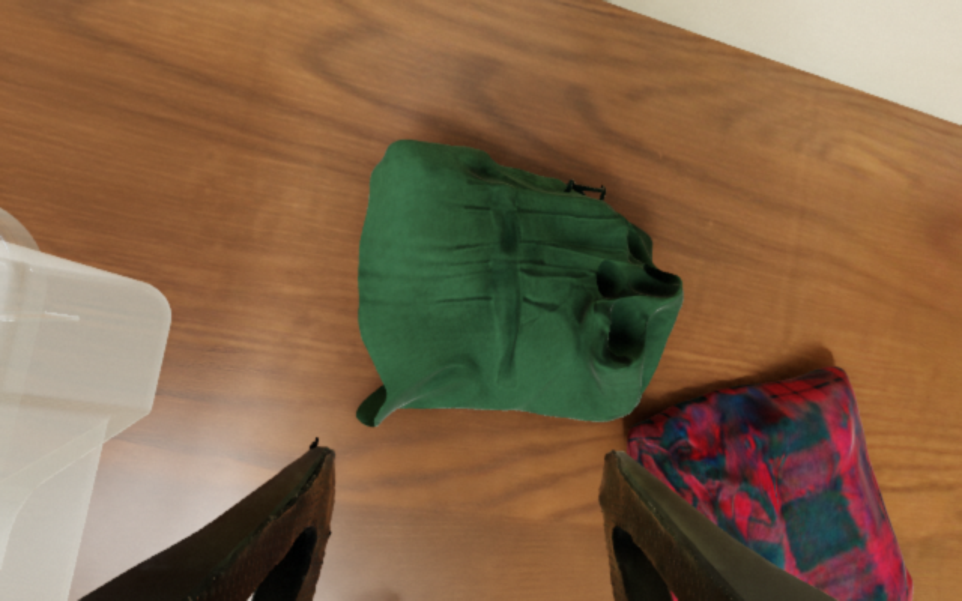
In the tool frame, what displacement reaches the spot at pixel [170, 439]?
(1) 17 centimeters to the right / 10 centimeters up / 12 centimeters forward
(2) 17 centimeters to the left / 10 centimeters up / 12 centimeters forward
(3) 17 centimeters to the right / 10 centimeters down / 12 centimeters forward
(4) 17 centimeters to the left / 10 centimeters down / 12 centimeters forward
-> 4
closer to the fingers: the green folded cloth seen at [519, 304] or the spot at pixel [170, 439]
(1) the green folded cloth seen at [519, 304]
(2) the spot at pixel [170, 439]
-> 1
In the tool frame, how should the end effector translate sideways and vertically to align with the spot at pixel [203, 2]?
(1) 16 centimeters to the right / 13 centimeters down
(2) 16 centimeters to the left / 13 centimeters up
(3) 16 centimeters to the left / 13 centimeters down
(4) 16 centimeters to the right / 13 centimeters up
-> 2
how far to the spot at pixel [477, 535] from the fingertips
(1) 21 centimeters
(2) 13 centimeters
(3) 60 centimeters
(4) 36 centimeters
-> 1
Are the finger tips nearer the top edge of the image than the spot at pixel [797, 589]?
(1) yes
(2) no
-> 1
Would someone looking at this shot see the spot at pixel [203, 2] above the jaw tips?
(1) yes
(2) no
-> 1
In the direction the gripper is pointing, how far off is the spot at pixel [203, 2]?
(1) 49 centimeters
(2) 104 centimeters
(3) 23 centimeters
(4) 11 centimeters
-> 3
